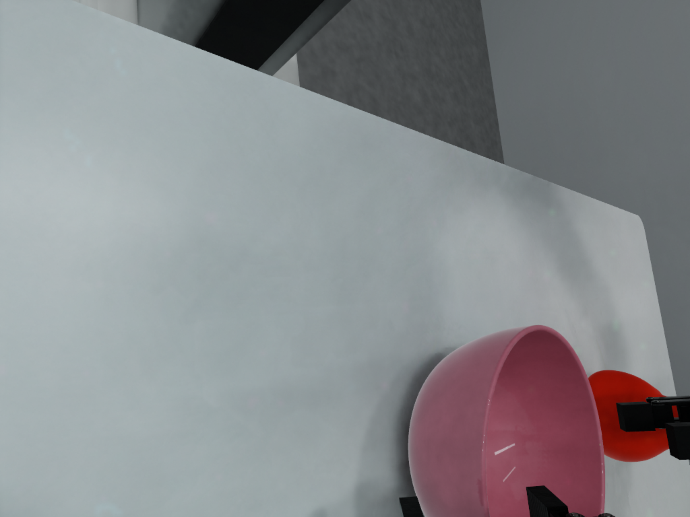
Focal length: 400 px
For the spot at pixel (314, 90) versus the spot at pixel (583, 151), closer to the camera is the spot at pixel (314, 90).
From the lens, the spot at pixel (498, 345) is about 0.21 m away.
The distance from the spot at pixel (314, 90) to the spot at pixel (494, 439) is 1.21 m.
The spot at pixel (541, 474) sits 0.28 m from the camera.
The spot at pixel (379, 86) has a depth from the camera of 1.50 m.
